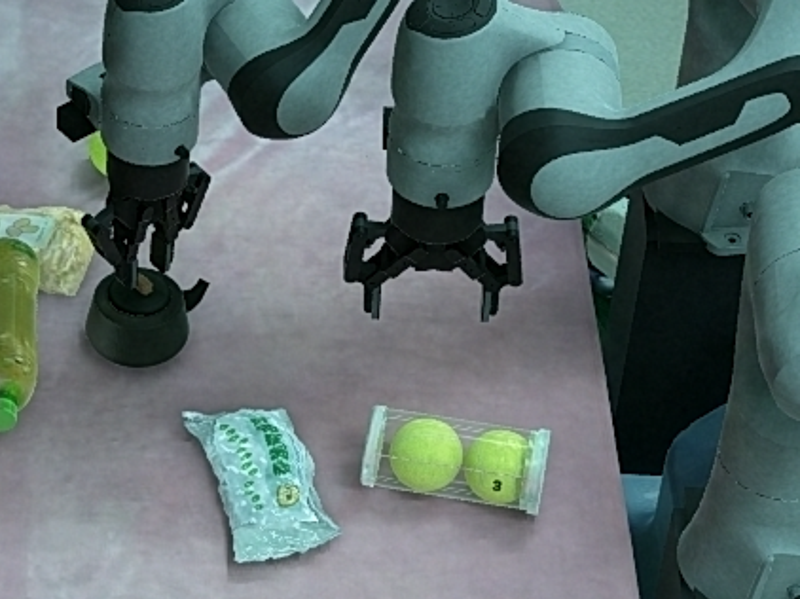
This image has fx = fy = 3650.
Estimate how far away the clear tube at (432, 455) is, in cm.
328.5
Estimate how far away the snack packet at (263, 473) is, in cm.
349.8
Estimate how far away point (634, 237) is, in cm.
367.1
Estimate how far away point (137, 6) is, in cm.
312.8
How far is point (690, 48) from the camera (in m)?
3.465
